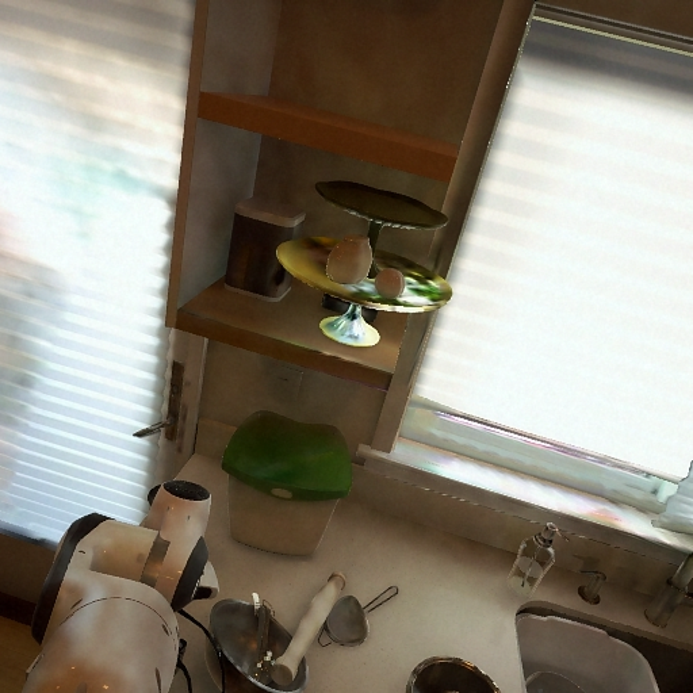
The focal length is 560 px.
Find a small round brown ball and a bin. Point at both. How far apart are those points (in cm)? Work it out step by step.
Small round brown ball: pixel (395, 286), depth: about 88.7 cm
Bin: pixel (279, 455), depth: about 116.5 cm
Difference in the image plane: about 38.7 cm
Depth difference = 116.5 - 88.7 = 27.8 cm
Straight-line distance = sqrt(difference in the image plane^2 + depth difference^2) = sqrt(38.7^2 + 27.8^2) = 47.7 cm
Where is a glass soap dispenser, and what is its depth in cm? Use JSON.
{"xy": [538, 550], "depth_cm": 122.4}
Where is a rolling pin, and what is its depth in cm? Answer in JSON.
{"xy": [283, 669], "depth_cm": 90.2}
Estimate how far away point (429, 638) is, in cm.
111.7
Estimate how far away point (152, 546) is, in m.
0.719
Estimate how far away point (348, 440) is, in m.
1.379
